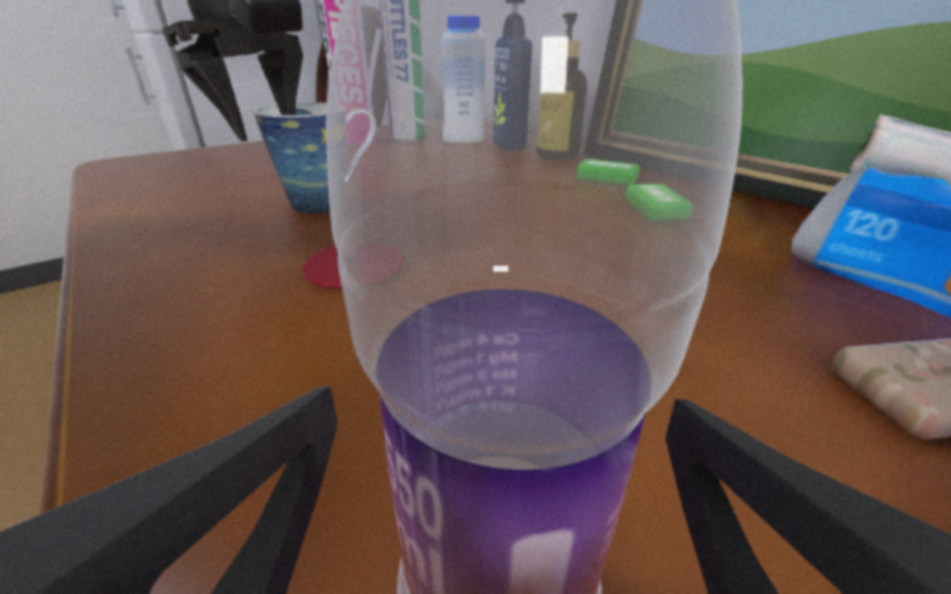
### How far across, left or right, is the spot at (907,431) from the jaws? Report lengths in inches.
right 8.4 in

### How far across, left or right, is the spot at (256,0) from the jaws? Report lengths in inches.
left 7.3 in

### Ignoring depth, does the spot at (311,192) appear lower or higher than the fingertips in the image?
higher

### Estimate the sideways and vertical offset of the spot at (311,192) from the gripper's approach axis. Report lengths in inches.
left 8.2 in and down 1.5 in

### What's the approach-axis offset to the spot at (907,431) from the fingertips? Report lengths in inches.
3.6 in

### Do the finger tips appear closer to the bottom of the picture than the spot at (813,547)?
no

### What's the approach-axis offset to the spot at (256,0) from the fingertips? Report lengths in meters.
0.290 m

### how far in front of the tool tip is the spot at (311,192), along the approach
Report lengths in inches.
14.9 in

